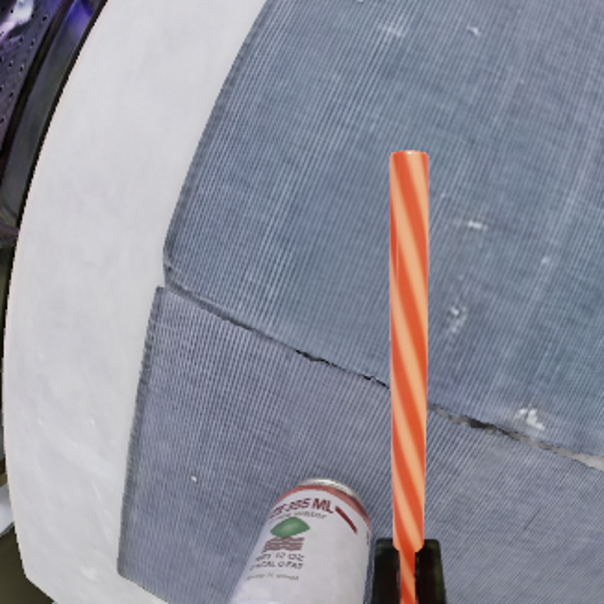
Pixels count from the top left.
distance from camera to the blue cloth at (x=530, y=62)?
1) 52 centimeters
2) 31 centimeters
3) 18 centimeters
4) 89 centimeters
3
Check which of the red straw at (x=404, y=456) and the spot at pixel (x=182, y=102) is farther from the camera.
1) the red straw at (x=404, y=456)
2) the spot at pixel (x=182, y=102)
2
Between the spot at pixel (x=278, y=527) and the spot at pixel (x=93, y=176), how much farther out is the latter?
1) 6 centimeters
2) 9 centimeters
1
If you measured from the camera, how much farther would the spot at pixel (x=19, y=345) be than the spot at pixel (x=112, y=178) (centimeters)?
6 centimeters.
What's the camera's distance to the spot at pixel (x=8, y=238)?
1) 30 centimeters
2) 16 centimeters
1
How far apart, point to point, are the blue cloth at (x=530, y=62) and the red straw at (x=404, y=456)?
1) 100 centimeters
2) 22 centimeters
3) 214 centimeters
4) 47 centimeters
2
